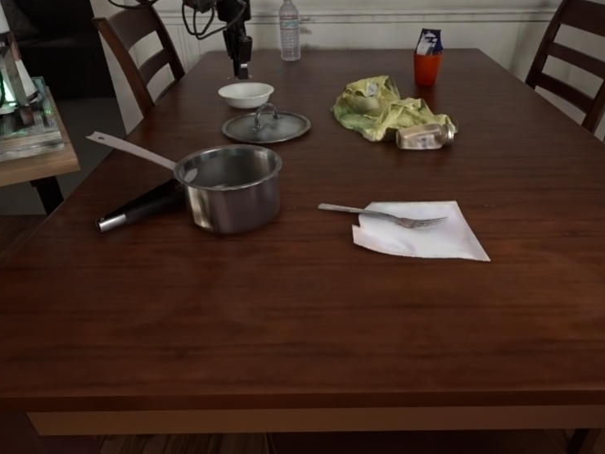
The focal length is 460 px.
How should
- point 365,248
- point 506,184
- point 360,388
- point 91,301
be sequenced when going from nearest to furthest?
point 360,388
point 91,301
point 365,248
point 506,184

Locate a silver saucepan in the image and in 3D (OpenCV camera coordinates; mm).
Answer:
[232,201], at (-94, -34, 641)

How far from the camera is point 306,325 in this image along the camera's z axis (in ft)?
1.671

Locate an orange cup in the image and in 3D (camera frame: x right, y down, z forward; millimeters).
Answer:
(423, 66), at (329, -430, 1246)

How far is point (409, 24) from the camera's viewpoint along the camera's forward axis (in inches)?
65.27

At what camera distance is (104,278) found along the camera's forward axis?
0.602 m

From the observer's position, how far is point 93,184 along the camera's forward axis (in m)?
0.832

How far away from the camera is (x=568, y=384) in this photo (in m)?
0.422

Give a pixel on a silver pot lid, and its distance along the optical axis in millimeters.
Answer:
(275,125), 1014 millimeters

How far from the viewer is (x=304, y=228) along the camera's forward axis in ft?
2.235

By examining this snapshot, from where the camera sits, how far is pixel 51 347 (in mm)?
504

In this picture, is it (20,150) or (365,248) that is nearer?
(365,248)

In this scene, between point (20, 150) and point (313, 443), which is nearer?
point (313, 443)

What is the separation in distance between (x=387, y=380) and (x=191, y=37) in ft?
5.273

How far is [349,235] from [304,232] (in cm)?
6.6

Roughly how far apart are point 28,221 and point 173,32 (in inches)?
46.81

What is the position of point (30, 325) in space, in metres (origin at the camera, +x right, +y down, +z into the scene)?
(-0.302, 0.111, 0.534)

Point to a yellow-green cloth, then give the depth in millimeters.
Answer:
[354,106], 1079 millimeters

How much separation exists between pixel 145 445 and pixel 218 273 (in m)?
0.863

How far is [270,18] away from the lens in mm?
1681

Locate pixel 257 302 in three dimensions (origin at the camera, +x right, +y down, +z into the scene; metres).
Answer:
(-0.052, 0.090, 0.546)
